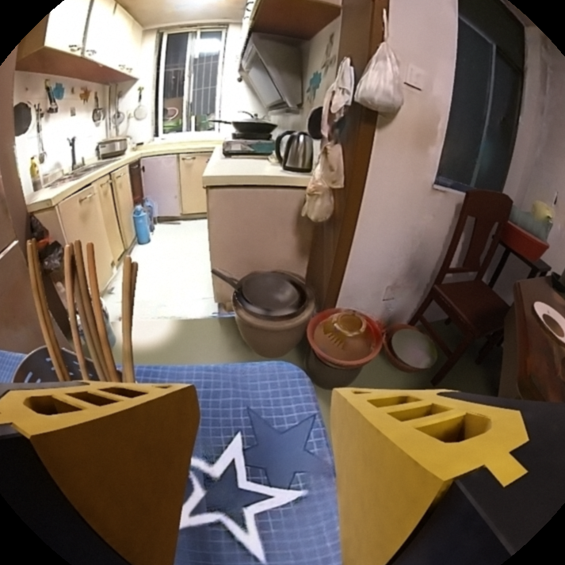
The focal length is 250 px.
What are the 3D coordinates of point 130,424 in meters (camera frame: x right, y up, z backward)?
(-0.028, -0.026, -0.034)

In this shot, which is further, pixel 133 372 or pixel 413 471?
pixel 133 372

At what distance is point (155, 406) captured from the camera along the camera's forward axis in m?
0.045

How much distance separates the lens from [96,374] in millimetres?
166

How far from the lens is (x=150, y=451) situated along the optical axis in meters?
0.038

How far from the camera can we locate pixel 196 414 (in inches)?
2.73

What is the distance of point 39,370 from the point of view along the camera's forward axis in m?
0.148

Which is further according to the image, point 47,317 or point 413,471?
point 47,317

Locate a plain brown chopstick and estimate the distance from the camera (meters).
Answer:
(47, 310), 0.136 meters

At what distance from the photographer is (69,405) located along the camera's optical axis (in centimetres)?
2.8

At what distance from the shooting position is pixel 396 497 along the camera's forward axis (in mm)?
19

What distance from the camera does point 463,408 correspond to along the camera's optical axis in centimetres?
3.0

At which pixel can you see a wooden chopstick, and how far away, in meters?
[71, 299], 0.126 meters

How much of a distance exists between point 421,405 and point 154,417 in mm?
55

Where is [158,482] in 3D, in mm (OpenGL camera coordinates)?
(-28, -44, -37)

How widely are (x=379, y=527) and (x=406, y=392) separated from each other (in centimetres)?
3.6

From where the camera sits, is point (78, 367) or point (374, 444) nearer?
point (374, 444)

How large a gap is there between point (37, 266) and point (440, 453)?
23.4 cm

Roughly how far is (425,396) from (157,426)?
0.060 m
